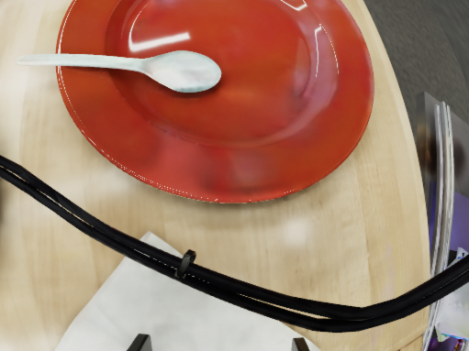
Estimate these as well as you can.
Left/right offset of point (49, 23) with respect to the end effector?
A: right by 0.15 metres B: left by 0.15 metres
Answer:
B: left by 0.15 metres
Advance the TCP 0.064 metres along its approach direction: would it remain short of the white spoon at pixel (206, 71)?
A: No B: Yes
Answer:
A: No
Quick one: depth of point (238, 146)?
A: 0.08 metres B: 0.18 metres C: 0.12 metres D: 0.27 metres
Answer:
B: 0.18 metres
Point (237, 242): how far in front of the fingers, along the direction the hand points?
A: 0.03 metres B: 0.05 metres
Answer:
A: 0.03 metres
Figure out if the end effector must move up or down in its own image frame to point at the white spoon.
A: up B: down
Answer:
A: up
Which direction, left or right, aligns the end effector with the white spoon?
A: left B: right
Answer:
A: left
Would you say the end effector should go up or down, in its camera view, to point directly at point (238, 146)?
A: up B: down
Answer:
A: up
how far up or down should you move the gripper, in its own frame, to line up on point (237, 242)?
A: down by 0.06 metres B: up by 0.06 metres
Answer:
B: up by 0.06 metres
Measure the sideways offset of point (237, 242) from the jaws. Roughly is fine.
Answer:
right by 0.01 metres
